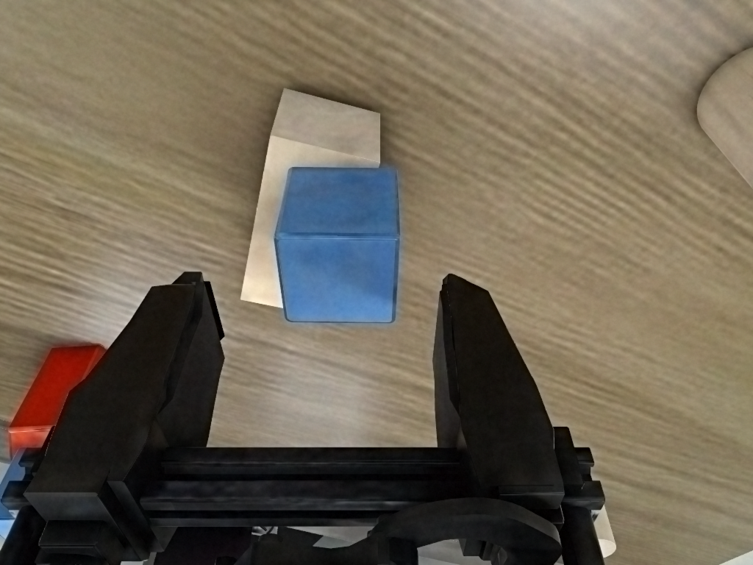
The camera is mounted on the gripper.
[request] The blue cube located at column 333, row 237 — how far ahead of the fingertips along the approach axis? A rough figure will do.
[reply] Approximately 1 cm
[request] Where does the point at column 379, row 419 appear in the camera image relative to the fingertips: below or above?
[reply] Below
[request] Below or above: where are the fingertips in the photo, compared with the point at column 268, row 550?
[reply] Above
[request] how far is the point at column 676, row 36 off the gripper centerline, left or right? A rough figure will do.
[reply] 9 cm right
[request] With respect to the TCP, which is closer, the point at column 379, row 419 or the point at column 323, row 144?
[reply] The point at column 323, row 144
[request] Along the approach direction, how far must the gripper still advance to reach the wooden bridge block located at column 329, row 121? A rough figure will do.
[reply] Approximately 6 cm
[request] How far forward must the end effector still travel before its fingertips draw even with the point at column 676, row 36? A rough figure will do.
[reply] Approximately 7 cm
